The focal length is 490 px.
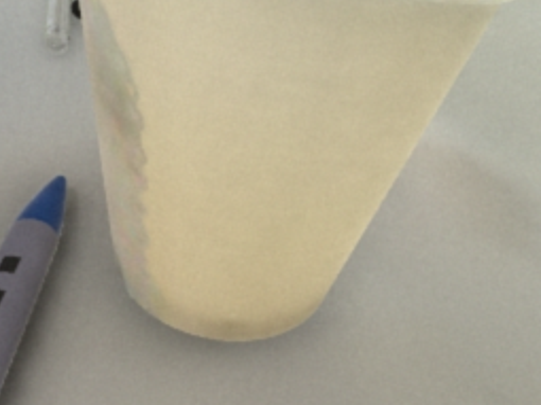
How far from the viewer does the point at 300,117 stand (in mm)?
61

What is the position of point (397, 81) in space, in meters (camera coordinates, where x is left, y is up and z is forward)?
(-0.016, 0.015, 0.061)

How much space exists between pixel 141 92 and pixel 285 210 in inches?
1.04

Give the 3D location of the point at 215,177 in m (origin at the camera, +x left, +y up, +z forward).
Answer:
(0.008, 0.004, 0.068)

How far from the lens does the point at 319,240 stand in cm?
8.0

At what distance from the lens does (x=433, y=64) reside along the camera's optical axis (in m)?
0.063

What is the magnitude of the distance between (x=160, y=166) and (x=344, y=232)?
0.108 feet

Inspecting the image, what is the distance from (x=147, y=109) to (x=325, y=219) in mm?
31

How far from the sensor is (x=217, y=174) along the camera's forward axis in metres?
0.068

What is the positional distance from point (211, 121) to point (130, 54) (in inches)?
0.53

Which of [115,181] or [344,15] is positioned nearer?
[344,15]

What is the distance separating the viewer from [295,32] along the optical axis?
0.053 metres

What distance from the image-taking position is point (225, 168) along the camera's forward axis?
0.220 feet

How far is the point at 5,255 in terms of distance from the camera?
3.48 inches

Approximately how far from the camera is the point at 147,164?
0.072 meters

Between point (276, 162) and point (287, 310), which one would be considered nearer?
point (276, 162)
